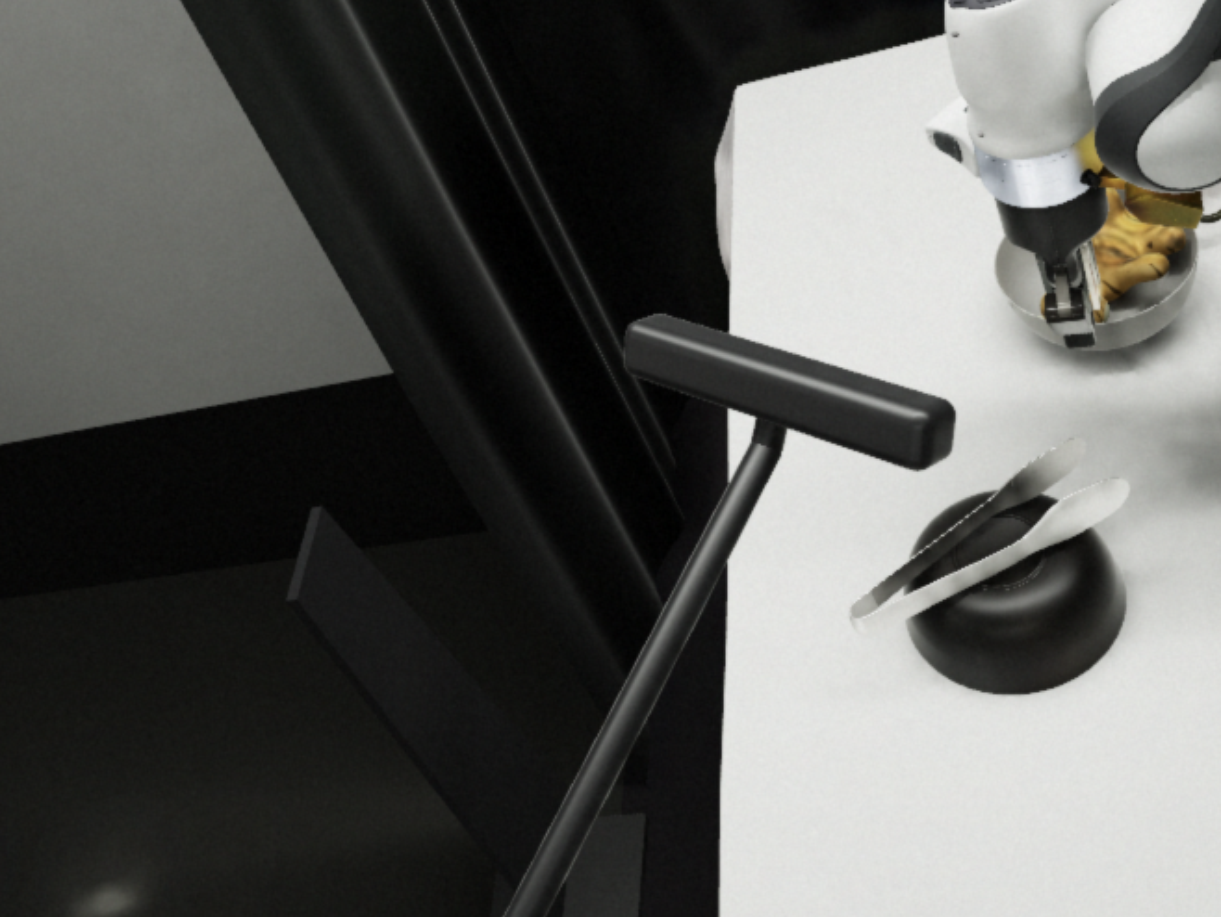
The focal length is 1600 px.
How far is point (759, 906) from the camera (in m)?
1.153
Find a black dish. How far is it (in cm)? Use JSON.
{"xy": [1064, 591], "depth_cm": 117.9}
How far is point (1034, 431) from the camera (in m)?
1.368
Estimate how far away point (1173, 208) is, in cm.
107.5
